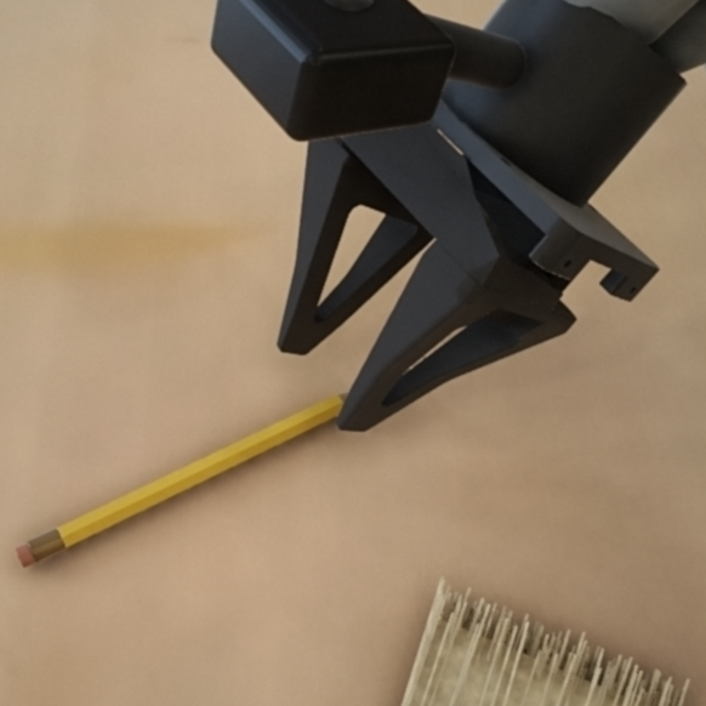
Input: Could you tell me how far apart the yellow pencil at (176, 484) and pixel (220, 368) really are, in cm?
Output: 5.6 centimeters
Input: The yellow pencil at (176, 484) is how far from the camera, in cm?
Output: 32.6 centimeters
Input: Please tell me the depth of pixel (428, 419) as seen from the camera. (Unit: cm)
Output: 35.7 centimeters
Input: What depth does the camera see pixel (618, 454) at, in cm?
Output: 35.1 centimeters
